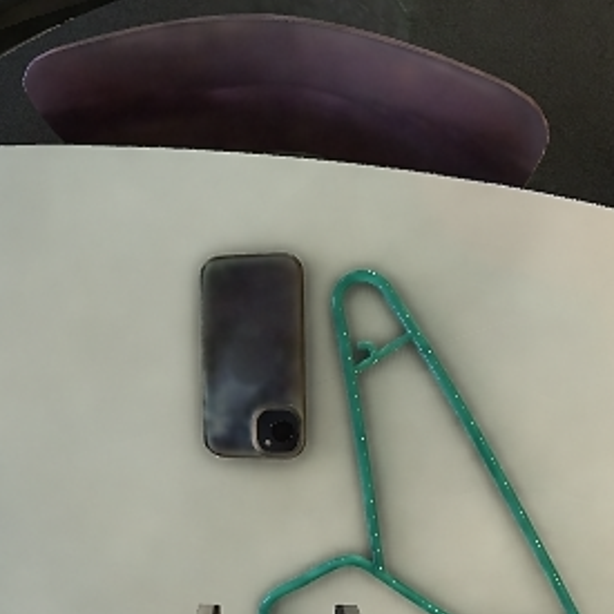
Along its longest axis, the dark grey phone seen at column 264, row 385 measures 6.0 inches.
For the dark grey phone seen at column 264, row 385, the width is 3.1 inches.
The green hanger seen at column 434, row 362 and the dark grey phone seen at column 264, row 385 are 4.9 inches apart.
